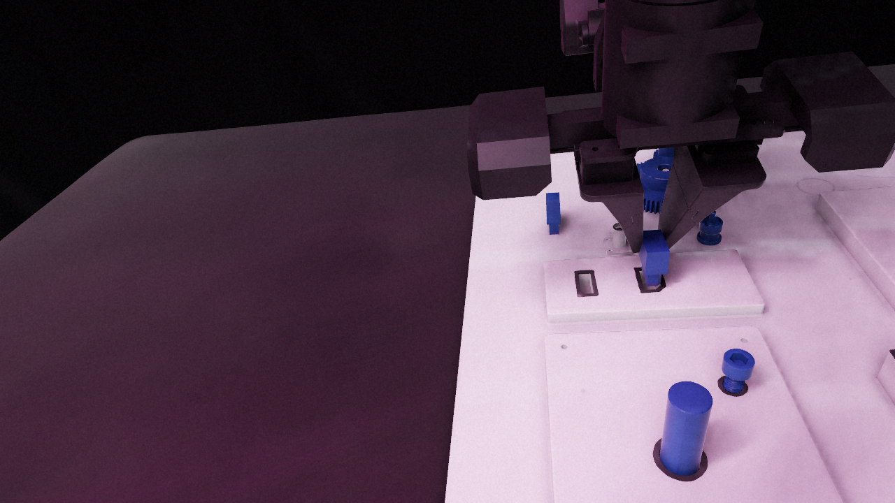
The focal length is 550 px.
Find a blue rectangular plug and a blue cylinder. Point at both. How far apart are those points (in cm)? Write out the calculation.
Blue rectangular plug: pixel (656, 258), depth ~ 30.7 cm
Blue cylinder: pixel (687, 439), depth ~ 21.9 cm
Difference across the image ~ 7.3 cm
Depth difference = 30.7 - 21.9 = 8.8 cm
Distance = sqrt(difference across the image**2 + depth difference**2) = sqrt(7.3**2 + 8.8**2) = 11.4 cm
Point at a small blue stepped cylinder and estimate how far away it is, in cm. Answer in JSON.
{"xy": [707, 233], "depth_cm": 35.5}
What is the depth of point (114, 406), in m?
0.33
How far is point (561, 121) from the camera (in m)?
0.27
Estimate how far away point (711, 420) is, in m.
0.25
